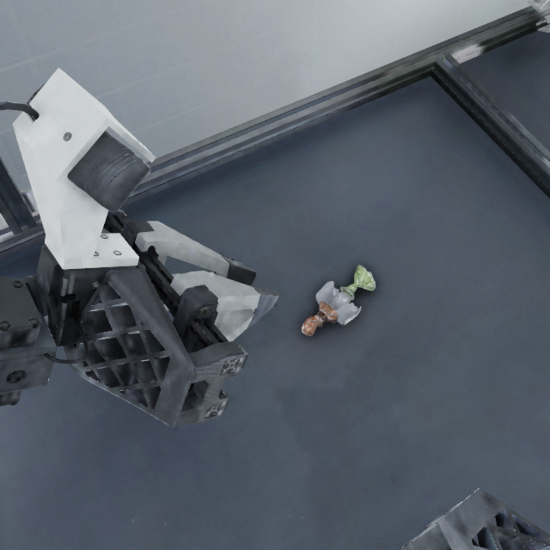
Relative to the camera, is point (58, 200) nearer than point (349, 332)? yes
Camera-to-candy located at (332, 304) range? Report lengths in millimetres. 482mm
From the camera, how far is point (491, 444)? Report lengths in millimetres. 433mm
